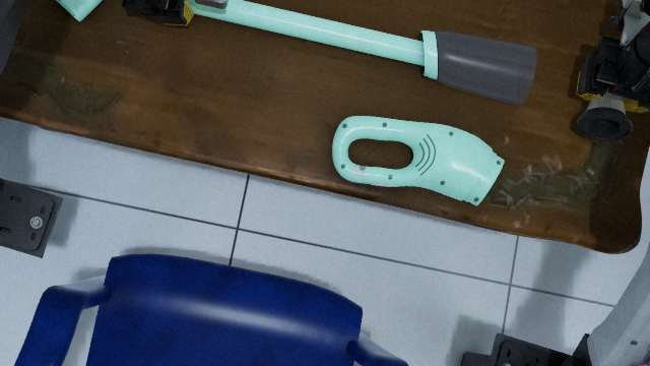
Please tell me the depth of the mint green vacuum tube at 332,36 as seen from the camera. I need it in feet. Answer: ~3.9 feet
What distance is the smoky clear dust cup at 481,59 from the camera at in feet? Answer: ~3.9 feet
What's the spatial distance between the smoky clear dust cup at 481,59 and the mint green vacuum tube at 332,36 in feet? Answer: ~0.6 feet
